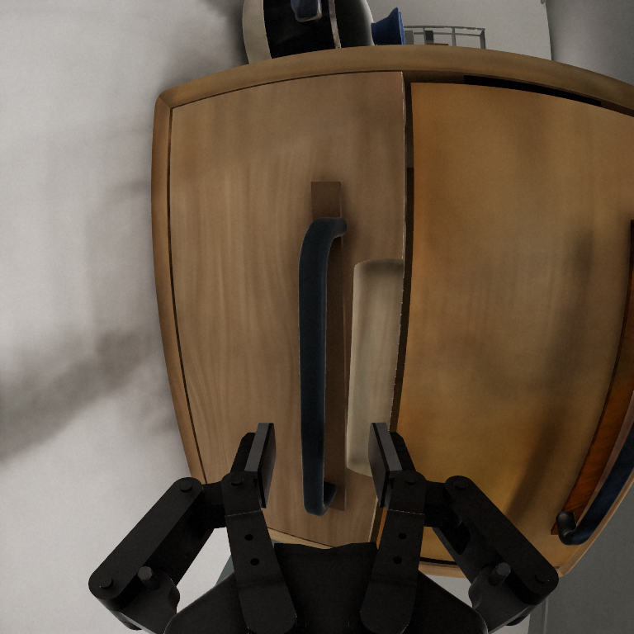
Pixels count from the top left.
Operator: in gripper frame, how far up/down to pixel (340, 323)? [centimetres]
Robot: 5.3 centimetres up.
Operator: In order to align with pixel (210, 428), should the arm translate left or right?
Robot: Left.
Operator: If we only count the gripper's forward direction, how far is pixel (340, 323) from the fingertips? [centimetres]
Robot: Approximately 2.4 centimetres.
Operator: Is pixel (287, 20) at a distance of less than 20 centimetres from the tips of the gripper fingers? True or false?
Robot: False.
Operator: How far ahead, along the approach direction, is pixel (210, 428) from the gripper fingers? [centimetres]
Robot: Approximately 5.8 centimetres.
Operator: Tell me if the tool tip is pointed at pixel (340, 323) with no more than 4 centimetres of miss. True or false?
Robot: False.
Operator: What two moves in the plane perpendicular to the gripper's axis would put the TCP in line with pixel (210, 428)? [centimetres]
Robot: 7.8 centimetres left and 3.6 centimetres down.
